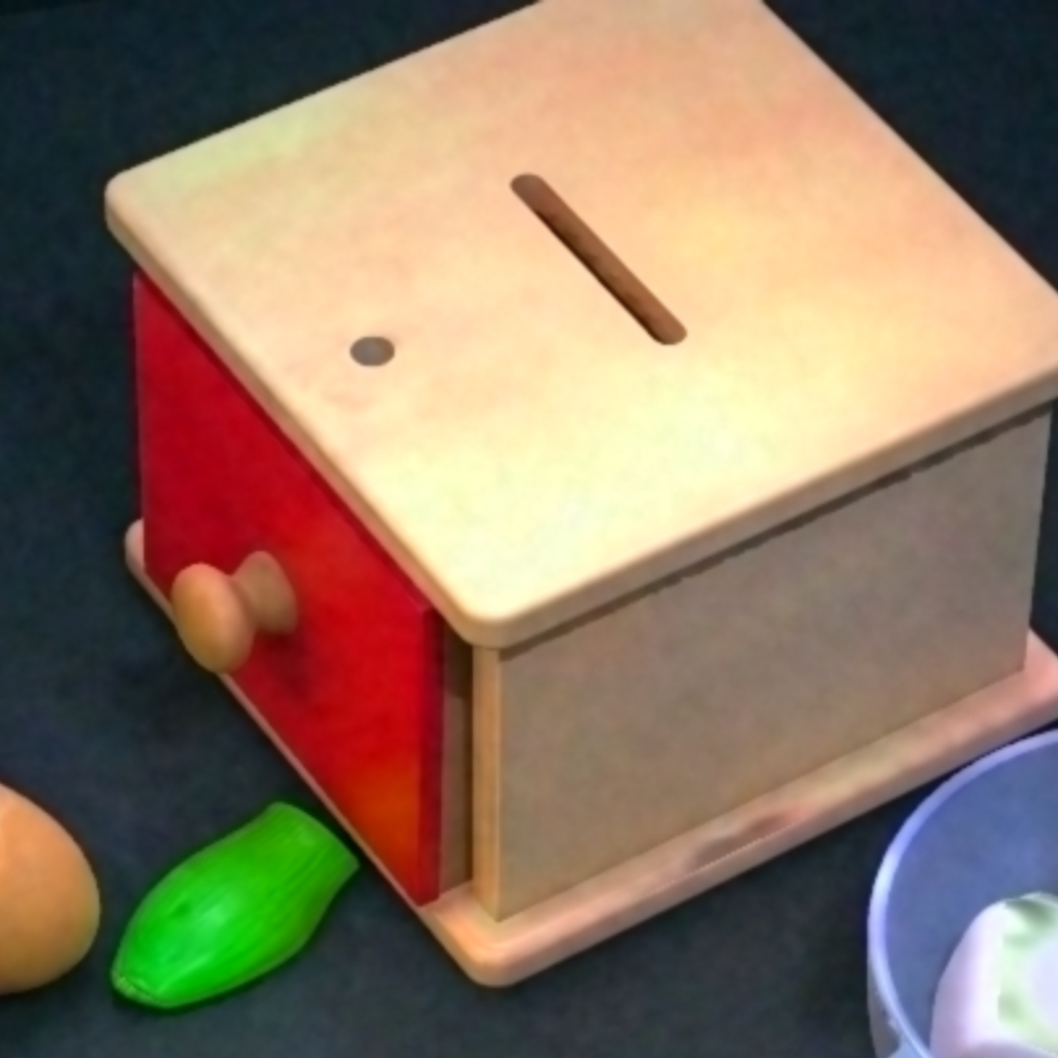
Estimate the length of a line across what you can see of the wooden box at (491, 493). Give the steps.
True span ≈ 18.7 cm
Edges: (183, 644), (1007, 243)
Span in pixels = √((1007 − 183)² + (644 − 243)²) = 916 px
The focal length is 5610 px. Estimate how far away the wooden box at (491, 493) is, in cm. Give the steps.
Distance from the camera = focal length × true span ÷ span in pixels = 5610 × 18.7 ÷ 916 = 114.5 cm
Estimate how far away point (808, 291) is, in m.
1.136
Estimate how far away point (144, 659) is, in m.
1.212
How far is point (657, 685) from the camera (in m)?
1.127
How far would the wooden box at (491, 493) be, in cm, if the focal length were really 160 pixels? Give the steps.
Distance from the camera = focal length × true span ÷ span in pixels = 160 × 18.7 ÷ 916 = 3.3 cm
